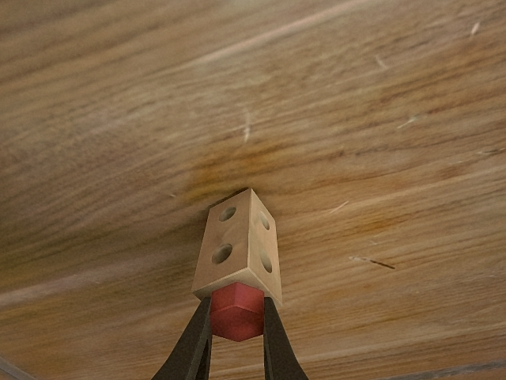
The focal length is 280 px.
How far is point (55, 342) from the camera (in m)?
0.261
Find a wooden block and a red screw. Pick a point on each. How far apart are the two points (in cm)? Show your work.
Wooden block: at (247, 241), depth ≈ 12.5 cm
Red screw: at (235, 314), depth ≈ 10.8 cm
Offset in the image plane ≈ 2.6 cm
Depth offset = 12.5 - 10.8 = 1.7 cm
Distance = √(offset in the image plane² + depth offset²) = √(2.6² + 1.7²) = 3.1 cm
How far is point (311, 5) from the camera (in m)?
0.118
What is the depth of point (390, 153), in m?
0.156
